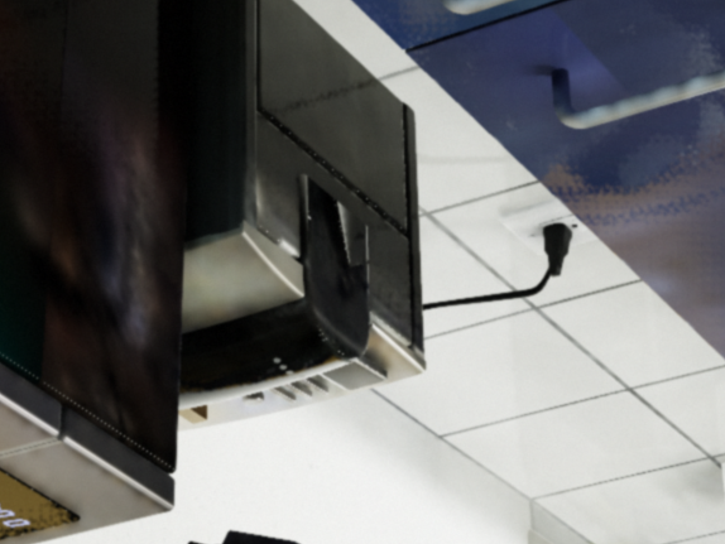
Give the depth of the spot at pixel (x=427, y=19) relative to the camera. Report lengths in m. 1.02 meters
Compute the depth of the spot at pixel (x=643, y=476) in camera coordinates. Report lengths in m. 2.46 meters
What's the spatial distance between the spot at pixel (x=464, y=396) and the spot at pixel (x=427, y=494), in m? 0.10 meters
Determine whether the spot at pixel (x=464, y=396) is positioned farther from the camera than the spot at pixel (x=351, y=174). Yes
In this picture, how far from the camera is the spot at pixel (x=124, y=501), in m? 1.24 meters
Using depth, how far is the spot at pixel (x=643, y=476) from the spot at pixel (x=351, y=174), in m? 1.07 meters
